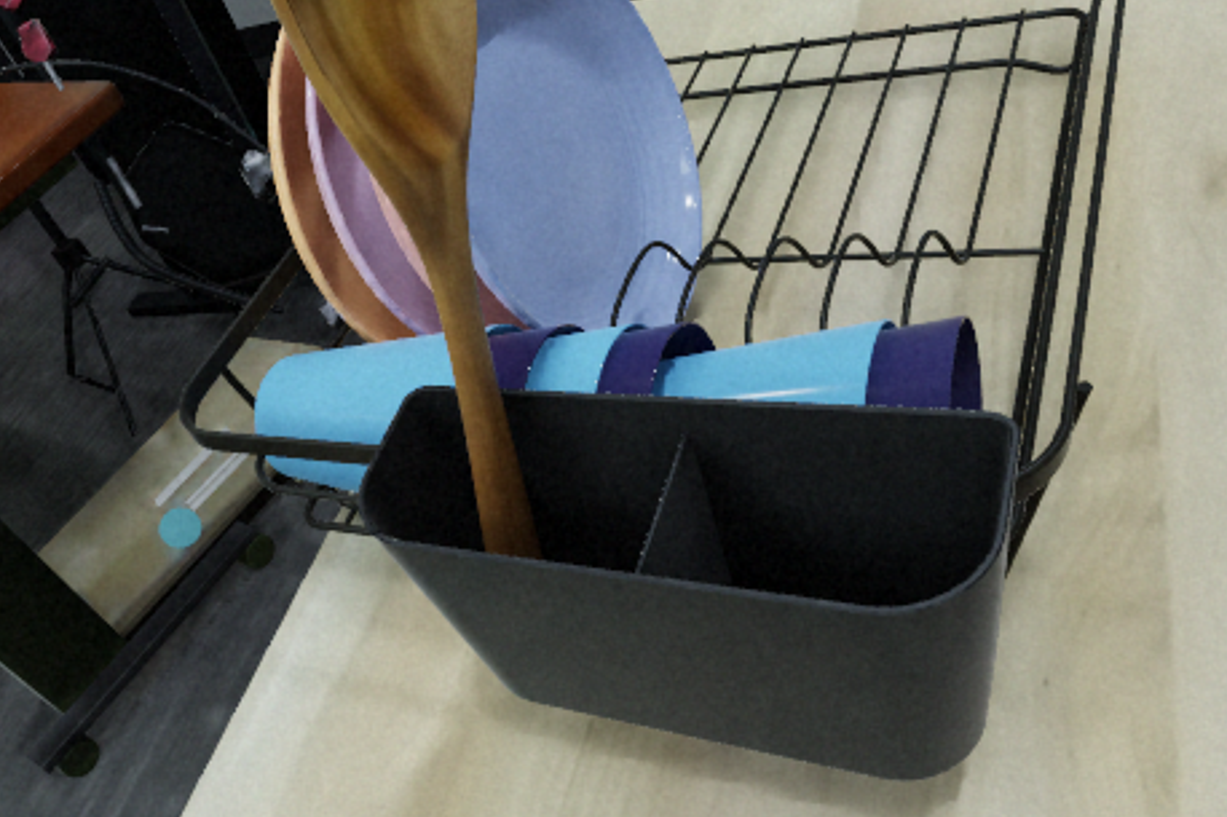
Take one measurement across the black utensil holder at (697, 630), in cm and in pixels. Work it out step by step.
Actual span: about 13.6 cm
Opposite edges: (402, 569), (1001, 599)
Span in the image = sqrt((1001 - 402)^2 + (599 - 569)^2) = 600 px
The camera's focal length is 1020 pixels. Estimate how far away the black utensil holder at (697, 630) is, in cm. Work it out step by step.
Distance = focal length * actual span / span in the image = 1020 * 13.6 / 600 = 23.1 cm
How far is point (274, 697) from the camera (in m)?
0.403
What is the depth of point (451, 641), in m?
0.392
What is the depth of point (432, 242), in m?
0.230
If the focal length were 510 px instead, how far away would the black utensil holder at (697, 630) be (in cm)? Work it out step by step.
Distance = focal length * actual span / span in the image = 510 * 13.6 / 600 = 11.6 cm
